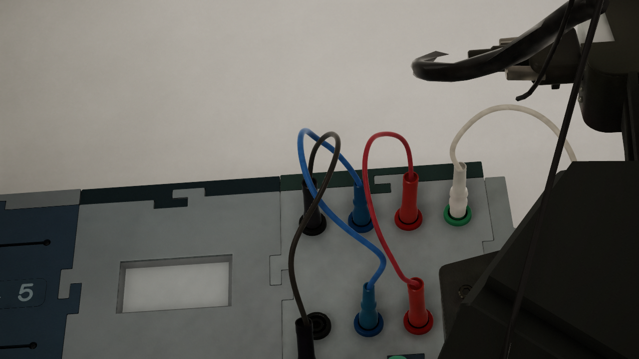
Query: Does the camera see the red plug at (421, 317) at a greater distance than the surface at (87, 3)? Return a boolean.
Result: False
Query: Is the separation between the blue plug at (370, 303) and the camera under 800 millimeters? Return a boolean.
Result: True
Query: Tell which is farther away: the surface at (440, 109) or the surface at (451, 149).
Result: The surface at (440, 109) is further away.
